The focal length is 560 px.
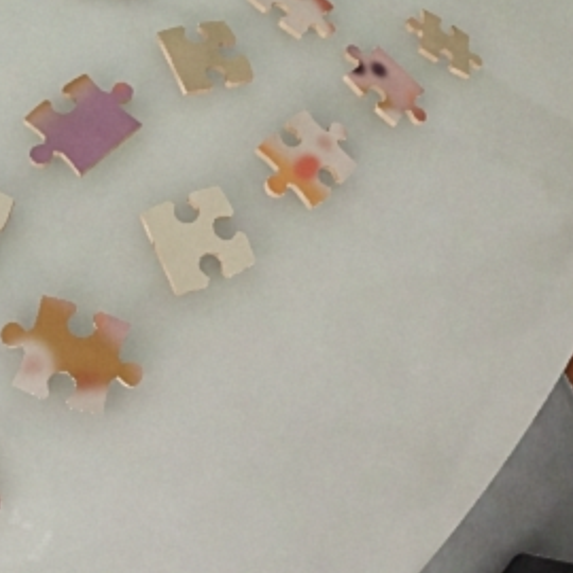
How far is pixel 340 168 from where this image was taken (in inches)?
4.91

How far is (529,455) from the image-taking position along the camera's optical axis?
41.0 centimetres

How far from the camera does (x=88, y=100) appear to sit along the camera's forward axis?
10.6cm

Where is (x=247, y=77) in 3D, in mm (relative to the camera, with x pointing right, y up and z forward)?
(-7, 48, 121)

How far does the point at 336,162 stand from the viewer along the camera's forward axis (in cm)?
12.5

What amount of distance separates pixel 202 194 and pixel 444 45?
9.3 centimetres

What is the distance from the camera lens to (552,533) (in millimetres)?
407

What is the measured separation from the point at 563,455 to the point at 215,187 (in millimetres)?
435

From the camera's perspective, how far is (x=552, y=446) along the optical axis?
16.63 inches

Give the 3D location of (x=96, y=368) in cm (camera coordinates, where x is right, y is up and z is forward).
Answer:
(-3.4, -1.5, 9.4)

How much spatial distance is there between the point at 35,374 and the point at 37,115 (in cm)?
5.2

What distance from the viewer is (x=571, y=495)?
1.387ft

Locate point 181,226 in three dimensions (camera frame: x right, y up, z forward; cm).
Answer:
(-2.0, 1.2, 10.7)

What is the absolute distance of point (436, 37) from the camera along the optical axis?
15.1 cm

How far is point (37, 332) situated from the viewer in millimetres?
92

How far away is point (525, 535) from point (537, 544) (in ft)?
0.065
